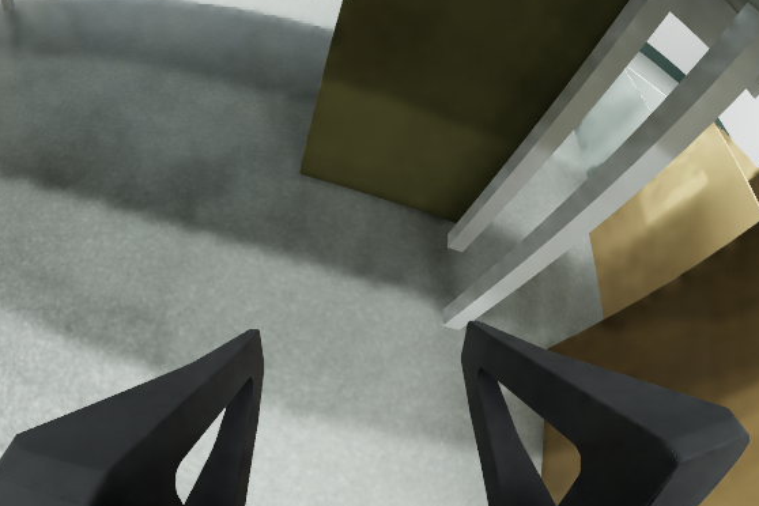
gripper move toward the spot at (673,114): 34.6 cm to the right, 8.7 cm up, 25.0 cm forward
